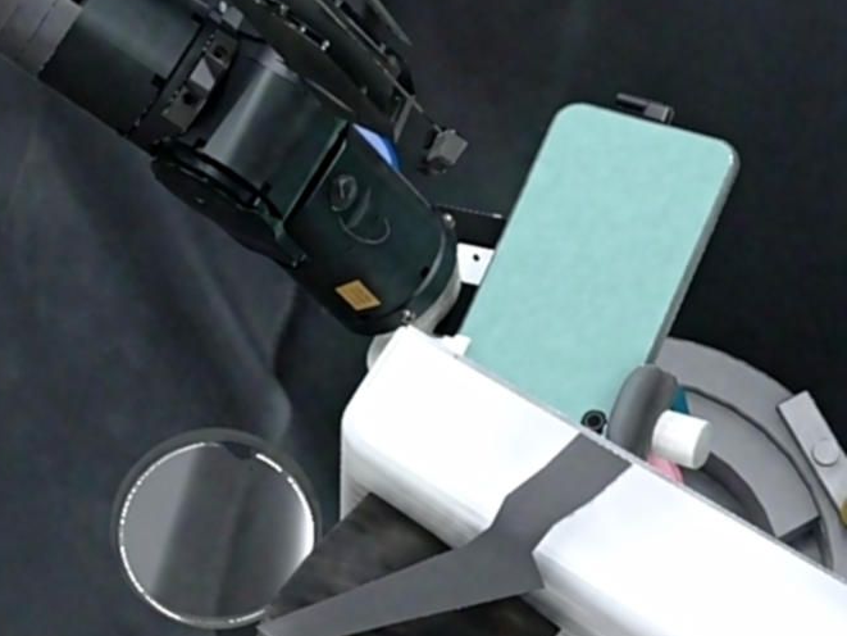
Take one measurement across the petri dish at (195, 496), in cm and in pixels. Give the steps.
Actual size: about 9.5 cm
Opposite edges: (147, 606), (272, 442)
Size in pixels = sqrt((272 - 147)^2 + (606 - 442)^2) = 206 px
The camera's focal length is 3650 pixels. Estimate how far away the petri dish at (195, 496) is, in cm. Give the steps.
Depth = focal length * actual size / size in pixels = 3650 * 9.5 / 206 = 168.3 cm
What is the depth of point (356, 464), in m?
1.003
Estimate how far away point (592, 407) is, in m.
1.355
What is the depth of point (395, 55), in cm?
124.7
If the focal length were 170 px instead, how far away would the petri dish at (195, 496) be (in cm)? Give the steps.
Depth = focal length * actual size / size in pixels = 170 * 9.5 / 206 = 7.8 cm
